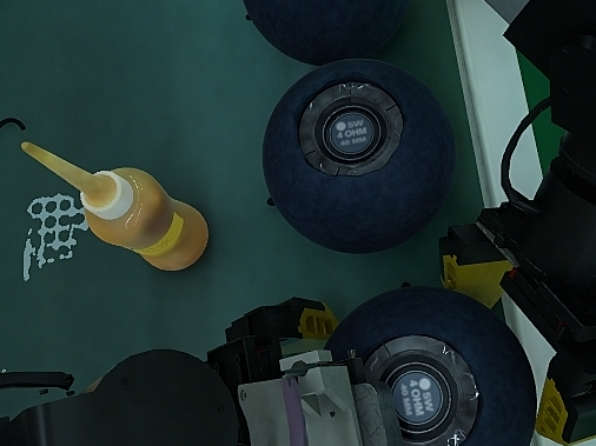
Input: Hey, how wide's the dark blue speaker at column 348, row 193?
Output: 12.2 centimeters
